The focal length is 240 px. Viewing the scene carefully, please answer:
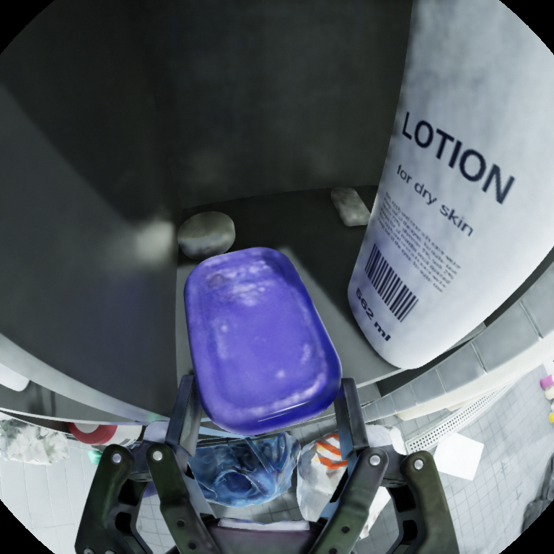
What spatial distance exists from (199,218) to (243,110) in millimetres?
100

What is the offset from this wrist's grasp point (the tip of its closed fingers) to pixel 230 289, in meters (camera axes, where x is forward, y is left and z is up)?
(0.014, 0.021, 0.044)

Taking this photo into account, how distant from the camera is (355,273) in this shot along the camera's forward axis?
14.0 cm

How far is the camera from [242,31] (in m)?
0.115

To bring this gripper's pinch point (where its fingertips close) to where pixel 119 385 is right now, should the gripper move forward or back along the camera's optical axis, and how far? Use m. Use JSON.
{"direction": "back", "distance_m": 0.051}

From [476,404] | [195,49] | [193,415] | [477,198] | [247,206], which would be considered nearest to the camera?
[477,198]

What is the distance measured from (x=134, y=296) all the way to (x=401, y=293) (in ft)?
0.395

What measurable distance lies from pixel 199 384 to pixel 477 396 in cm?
73.5

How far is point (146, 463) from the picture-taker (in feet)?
0.225

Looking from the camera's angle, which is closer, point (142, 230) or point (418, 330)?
point (418, 330)

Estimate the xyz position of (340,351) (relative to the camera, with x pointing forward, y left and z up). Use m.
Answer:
(0.141, -0.038, -0.045)

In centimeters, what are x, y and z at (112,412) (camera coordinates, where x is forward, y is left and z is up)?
(8.2, 7.5, -6.2)

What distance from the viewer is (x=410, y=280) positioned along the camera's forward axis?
0.298 feet

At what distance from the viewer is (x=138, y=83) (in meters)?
0.105

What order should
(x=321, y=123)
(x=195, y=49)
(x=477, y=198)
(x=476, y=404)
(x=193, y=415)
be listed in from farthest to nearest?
(x=476, y=404)
(x=321, y=123)
(x=195, y=49)
(x=193, y=415)
(x=477, y=198)

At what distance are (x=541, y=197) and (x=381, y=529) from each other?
2.873 feet

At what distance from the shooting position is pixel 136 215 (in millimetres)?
113

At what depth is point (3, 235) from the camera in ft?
0.093

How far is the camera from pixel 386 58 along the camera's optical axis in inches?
5.59

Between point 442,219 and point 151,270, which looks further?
point 151,270

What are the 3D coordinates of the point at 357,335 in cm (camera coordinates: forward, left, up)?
(14.7, -5.1, -3.7)

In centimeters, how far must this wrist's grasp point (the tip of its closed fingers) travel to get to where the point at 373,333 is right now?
6.4

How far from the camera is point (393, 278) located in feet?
0.330

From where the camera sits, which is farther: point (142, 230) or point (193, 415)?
point (142, 230)

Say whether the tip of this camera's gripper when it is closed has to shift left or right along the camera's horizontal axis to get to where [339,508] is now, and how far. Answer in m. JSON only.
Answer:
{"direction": "right", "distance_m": 0.025}

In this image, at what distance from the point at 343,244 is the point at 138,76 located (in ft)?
0.664

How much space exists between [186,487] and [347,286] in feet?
0.506
